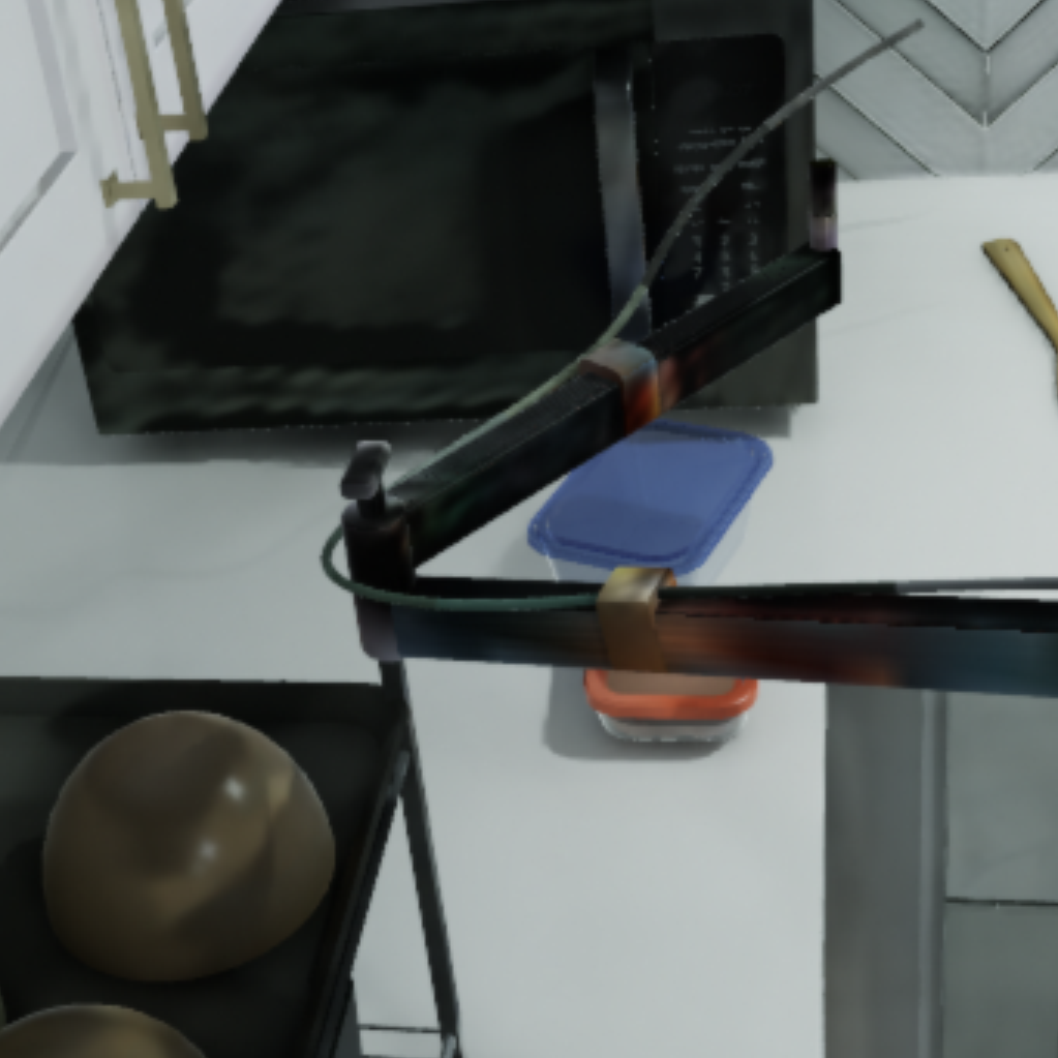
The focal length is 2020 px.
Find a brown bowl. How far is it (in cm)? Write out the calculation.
Location: (172, 817)
Opposite edges: (43, 845), (334, 845)
Apparent size = 334 - 43 = 291 px
Physical size ~ 10.8 cm
Distance from the camera = focal length * physical size / apparent size = 2020 * 10.8 / 291 = 75.0 cm
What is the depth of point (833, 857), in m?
1.379
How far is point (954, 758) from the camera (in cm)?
129.1
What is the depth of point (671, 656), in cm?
64.5
